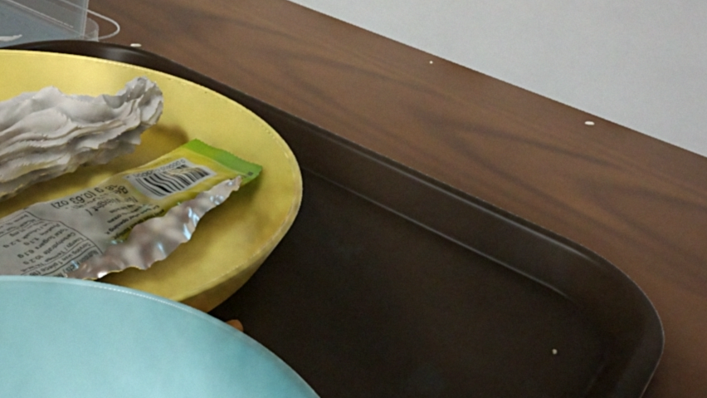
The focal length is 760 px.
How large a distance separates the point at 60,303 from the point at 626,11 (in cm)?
37.9

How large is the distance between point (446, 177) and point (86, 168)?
15.7 centimetres

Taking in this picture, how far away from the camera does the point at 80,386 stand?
0.159m

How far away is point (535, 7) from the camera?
466 mm

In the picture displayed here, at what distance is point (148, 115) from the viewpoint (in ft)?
0.940

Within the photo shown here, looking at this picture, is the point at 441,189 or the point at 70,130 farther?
the point at 441,189

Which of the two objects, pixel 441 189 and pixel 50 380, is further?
pixel 441 189

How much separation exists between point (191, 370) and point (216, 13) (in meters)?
0.394

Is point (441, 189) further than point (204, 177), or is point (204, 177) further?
point (441, 189)

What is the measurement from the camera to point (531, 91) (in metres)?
0.483

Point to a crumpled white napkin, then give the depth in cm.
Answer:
[25,135], 25.8 cm

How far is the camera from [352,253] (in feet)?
0.893

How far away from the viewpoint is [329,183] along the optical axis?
1.038 feet

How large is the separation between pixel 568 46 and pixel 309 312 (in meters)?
0.296

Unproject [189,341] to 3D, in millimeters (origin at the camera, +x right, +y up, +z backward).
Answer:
(-33, -28, -152)

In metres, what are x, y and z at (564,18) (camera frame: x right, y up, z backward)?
(0.128, 0.109, -0.458)

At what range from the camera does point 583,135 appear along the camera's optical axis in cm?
43.1

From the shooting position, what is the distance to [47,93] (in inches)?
10.87
